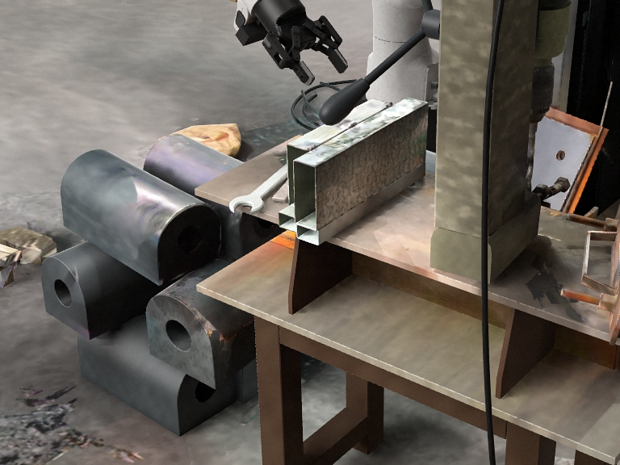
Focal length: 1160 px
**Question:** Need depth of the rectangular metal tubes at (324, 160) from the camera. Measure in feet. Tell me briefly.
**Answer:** It's roughly 5.0 feet from the lens.

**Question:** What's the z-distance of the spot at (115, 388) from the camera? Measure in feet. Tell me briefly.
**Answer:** It's about 7.3 feet away.

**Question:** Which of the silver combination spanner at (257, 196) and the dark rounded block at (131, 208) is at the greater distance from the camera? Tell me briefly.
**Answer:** The dark rounded block, I'd say.

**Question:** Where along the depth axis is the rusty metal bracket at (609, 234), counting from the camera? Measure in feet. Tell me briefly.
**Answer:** Estimated at 4.9 feet.

